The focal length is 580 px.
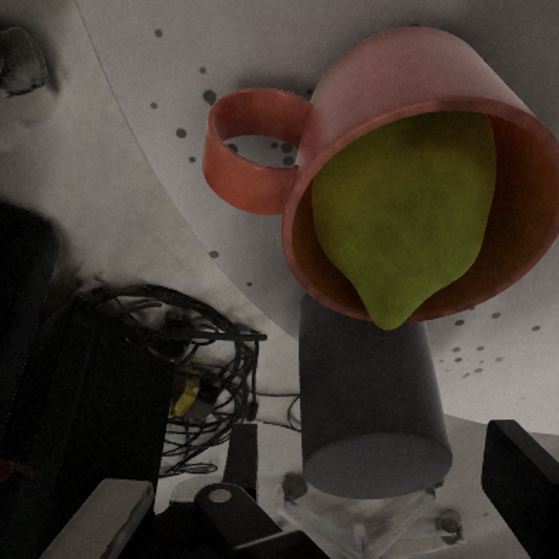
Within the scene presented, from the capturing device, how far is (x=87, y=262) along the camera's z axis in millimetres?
958

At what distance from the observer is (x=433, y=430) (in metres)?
0.152

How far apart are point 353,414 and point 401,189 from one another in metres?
0.063

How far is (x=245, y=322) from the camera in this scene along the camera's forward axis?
1069 millimetres

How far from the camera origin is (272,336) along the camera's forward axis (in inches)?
43.27

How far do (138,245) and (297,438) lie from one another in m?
0.685

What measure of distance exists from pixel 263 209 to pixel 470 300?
5.5cm

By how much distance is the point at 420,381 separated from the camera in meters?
0.162

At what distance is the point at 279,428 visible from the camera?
53.05 inches

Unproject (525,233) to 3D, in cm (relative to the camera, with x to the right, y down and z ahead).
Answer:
(5.5, -0.9, 13.4)

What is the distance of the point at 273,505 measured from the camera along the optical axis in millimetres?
1679

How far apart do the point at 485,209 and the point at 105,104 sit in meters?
0.722

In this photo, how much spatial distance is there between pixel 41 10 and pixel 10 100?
124mm

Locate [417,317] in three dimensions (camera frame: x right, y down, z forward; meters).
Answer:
(0.034, 0.010, 0.144)

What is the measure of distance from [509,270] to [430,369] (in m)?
0.045

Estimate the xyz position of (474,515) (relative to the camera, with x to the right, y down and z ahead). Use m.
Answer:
(0.618, 0.747, 1.747)

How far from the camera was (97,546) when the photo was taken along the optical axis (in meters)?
0.087

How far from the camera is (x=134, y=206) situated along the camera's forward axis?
88.2 cm
